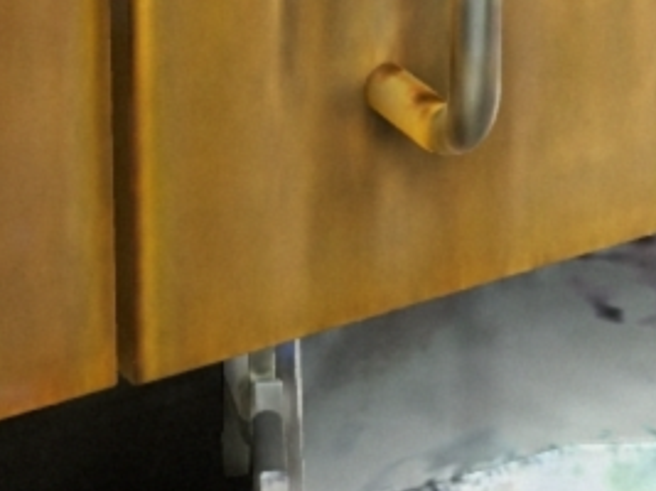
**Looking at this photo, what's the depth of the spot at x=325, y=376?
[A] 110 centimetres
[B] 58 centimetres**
[A]

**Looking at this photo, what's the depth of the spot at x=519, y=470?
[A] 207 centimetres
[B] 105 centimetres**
[B]

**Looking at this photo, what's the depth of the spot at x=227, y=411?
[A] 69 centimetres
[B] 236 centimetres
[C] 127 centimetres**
[C]

